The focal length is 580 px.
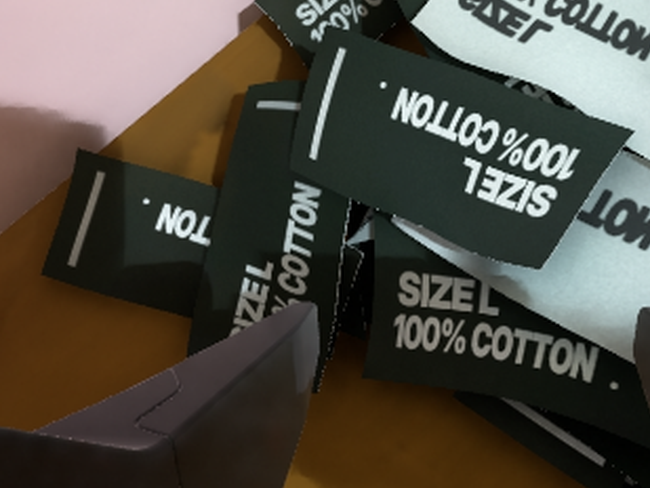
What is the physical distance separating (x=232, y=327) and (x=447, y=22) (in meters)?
0.107

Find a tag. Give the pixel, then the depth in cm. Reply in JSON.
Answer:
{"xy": [152, 234], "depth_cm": 19.6}

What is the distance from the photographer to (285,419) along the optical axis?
0.091 m

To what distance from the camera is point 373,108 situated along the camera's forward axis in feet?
0.535

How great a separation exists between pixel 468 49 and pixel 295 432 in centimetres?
11.1

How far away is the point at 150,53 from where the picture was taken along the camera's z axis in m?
0.213

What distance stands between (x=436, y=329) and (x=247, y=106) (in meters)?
0.093

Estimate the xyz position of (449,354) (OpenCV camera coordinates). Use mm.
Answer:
(34, 30, 156)

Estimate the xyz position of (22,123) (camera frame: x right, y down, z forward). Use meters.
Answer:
(-0.098, -0.040, 0.203)

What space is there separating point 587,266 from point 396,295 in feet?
0.171

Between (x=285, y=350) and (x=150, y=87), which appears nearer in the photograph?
(x=285, y=350)

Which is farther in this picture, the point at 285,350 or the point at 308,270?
the point at 308,270

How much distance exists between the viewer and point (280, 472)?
0.297ft

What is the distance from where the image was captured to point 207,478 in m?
0.068

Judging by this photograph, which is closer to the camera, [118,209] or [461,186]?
[461,186]

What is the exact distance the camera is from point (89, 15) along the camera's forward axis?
0.188 metres

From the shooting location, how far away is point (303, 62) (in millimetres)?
197

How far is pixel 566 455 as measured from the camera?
149mm
